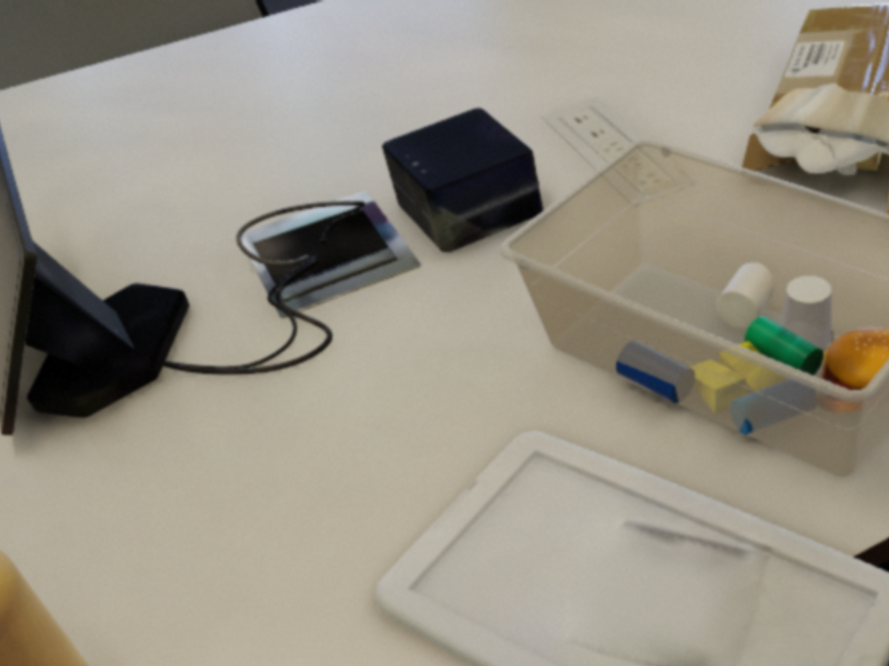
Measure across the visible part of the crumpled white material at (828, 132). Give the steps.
Physical size ≈ 7.7 cm
Edges: (828, 85), (828, 171)
Apparent size = 171 - 85 = 86 px
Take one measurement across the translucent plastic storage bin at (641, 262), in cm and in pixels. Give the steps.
Physical size ≈ 20.9 cm
Edges: (677, 404), (779, 179)
Apparent size = √((779 - 677)² + (404 - 179)²) = 247 px
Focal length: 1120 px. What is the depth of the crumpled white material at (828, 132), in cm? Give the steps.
Distance from the camera = focal length × physical size / apparent size = 1120 × 7.7 / 86 = 100.3 cm
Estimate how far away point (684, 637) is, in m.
0.756
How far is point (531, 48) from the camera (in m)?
1.395
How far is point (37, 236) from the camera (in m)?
1.200
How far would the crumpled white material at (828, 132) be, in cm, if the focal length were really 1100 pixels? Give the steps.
Distance from the camera = focal length × physical size / apparent size = 1100 × 7.7 / 86 = 98.5 cm
